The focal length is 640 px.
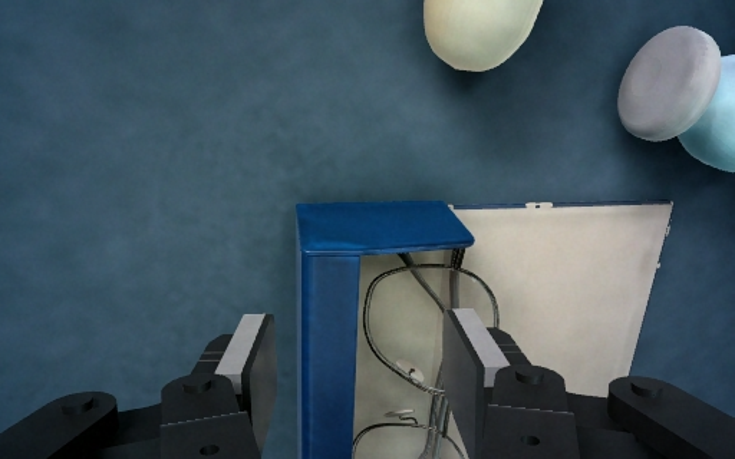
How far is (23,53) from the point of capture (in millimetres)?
184

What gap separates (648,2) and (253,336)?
0.165 m

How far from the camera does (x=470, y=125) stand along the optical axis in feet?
0.702

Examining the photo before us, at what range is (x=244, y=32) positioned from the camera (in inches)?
7.51

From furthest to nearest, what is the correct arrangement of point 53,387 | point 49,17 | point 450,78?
point 53,387
point 450,78
point 49,17

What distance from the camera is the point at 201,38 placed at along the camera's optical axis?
19.0 cm

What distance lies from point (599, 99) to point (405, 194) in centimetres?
7.3

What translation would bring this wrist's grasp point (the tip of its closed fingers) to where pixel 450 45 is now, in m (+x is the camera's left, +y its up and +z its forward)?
(-0.025, 0.082, 0.024)

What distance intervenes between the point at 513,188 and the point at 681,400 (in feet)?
0.426

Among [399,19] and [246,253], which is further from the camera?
[246,253]

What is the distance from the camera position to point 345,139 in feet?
0.688

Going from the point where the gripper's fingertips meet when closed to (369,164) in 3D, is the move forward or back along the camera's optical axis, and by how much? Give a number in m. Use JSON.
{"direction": "forward", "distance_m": 0.062}

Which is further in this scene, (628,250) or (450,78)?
(628,250)

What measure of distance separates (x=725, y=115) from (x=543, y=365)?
119 mm

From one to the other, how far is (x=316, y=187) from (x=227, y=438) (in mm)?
137

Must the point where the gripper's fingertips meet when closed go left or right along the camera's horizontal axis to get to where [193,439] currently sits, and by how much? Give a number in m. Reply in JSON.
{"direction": "left", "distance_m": 0.021}

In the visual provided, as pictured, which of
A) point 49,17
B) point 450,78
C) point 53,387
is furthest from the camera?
point 53,387

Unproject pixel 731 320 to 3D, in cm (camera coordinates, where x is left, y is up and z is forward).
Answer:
(-15.3, -3.8, 26.8)

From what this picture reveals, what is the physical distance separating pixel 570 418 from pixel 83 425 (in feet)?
0.240

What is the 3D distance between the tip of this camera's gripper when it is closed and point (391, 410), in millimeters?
115

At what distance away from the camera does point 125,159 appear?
0.661 ft

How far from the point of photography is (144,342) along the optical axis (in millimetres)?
230

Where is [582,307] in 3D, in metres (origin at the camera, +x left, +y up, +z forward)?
(-0.085, -0.031, 0.251)

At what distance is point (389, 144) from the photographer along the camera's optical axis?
0.697ft

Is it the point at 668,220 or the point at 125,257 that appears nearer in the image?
the point at 125,257

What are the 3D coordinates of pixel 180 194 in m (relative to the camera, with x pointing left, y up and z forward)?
(0.062, 0.012, 0.209)

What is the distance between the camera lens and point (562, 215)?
0.232 m
